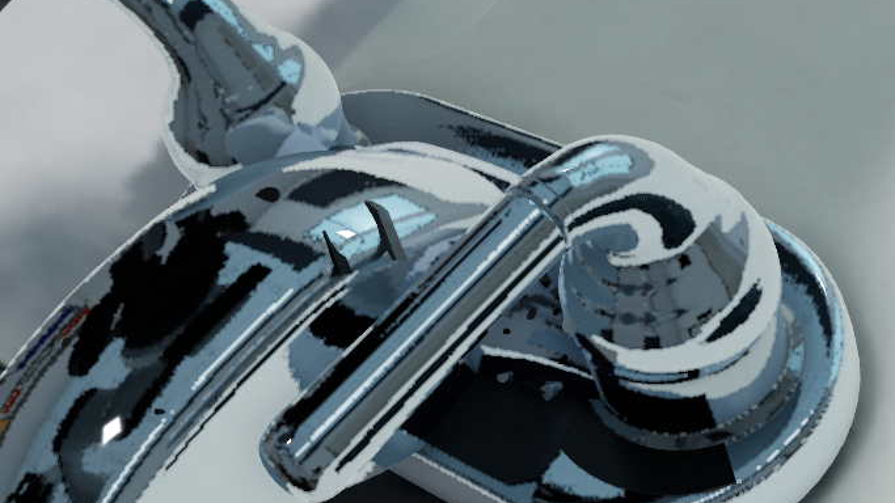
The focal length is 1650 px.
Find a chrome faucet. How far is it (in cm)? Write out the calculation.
Location: (558, 408)
Edges: (90, 274), (830, 274)
Span in pixels = 830 - 90 = 740 px
Actual span ≈ 11.5 cm
Depth = focal length × actual span / span in pixels = 1650 × 11.5 / 740 = 25.6 cm
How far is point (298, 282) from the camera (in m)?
0.235
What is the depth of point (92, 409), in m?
0.226
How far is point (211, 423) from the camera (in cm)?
22.7
